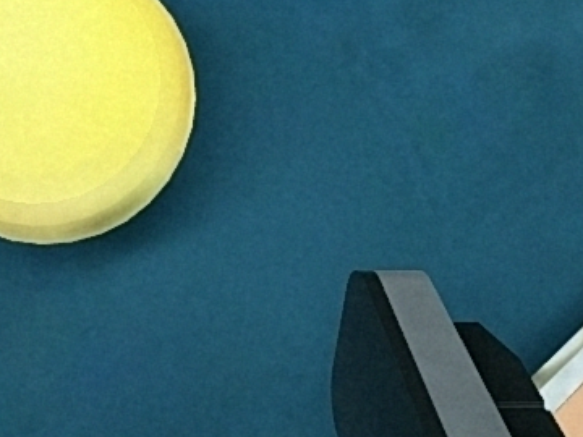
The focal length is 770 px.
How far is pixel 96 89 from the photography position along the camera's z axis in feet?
0.356

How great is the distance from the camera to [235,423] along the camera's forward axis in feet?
0.528

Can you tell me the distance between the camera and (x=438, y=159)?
6.69 inches

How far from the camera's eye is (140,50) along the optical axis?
0.374 ft

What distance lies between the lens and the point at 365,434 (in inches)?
3.23

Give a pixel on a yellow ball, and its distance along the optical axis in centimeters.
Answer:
(52, 36), 10.6 centimeters

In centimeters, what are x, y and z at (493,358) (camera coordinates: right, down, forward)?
(1.8, 1.3, 8.0)

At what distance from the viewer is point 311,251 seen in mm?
164

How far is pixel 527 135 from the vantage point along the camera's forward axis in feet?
0.570

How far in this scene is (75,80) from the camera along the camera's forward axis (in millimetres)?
107

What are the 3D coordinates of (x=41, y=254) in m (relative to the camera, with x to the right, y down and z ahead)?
(-0.051, 0.008, 0.153)
